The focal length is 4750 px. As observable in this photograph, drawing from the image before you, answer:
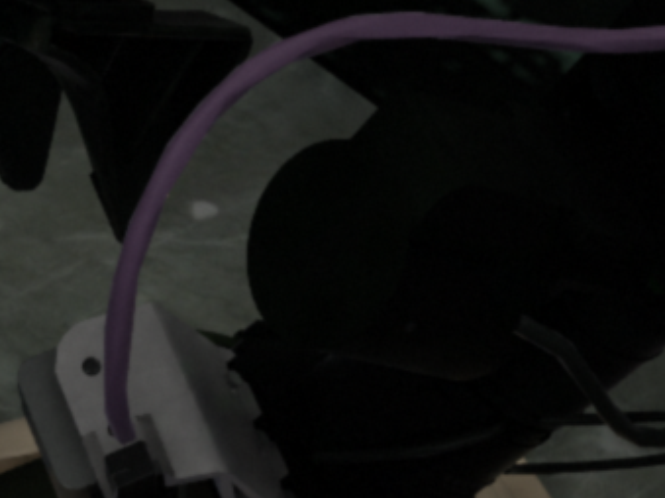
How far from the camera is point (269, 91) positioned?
183.1 cm

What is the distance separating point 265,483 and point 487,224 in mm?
113

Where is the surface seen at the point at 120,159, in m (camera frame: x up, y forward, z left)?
(0.028, 1.502, 0.067)

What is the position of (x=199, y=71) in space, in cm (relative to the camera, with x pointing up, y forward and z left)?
(5.6, 151.2, 4.2)

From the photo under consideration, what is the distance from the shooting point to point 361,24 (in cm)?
120.9

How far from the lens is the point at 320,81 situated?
183.2 centimetres

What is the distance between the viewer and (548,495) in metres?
1.633

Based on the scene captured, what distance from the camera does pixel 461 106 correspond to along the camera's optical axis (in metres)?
1.260

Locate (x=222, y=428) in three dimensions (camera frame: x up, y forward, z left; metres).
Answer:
(-0.049, 1.300, 0.030)

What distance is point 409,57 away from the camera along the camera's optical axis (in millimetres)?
1831

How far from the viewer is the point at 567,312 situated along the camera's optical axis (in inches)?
50.81

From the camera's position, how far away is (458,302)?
1.249m

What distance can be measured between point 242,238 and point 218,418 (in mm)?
493

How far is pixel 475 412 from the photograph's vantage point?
1314 mm
